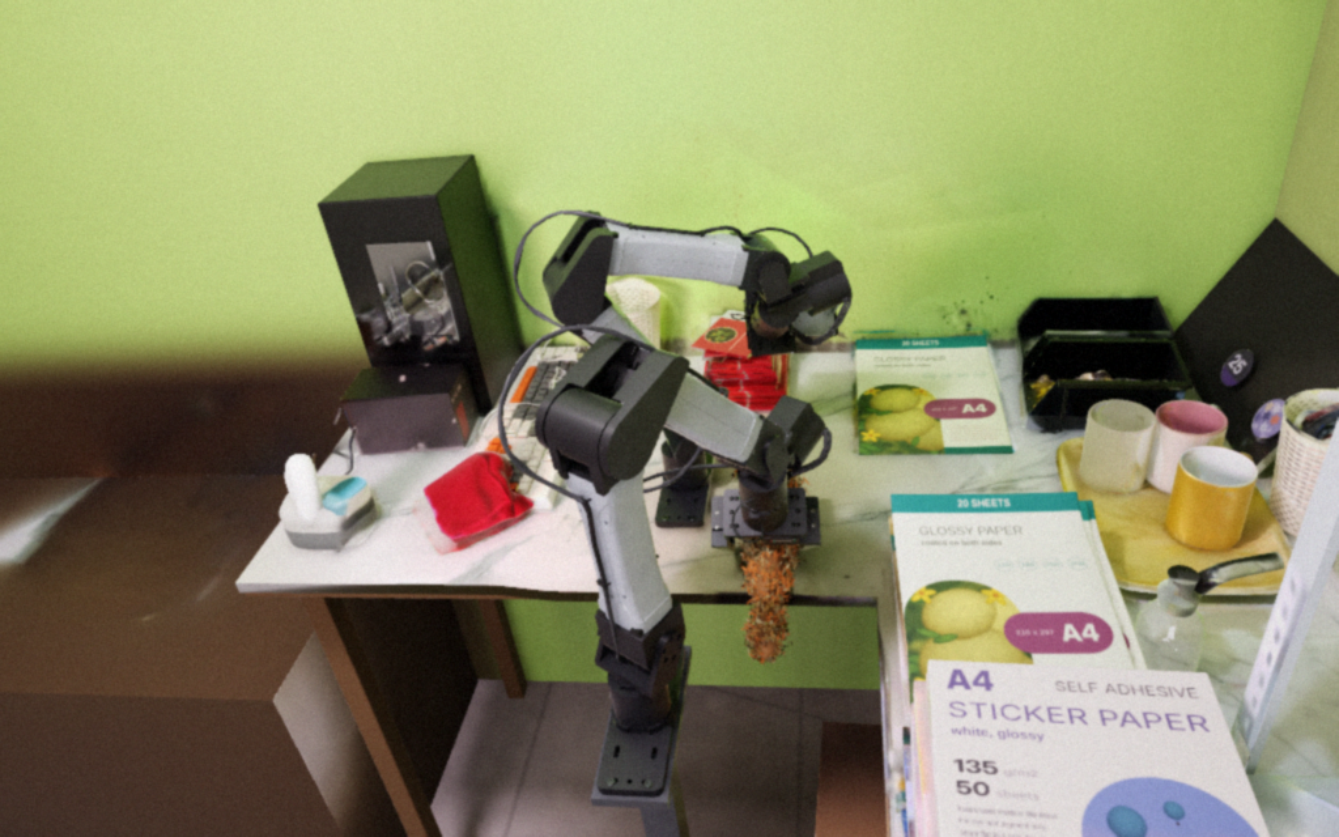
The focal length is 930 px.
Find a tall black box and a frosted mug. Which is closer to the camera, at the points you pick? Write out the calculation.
Tall black box: at (430, 270), depth ≈ 143.3 cm
Frosted mug: at (1114, 471), depth ≈ 123.4 cm
Depths: 123.4 < 143.3
Closer to the camera: frosted mug
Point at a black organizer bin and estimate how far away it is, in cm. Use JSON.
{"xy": [1096, 353], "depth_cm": 141.7}
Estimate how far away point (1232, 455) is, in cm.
114.5
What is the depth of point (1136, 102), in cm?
136.7
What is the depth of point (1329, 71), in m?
1.264
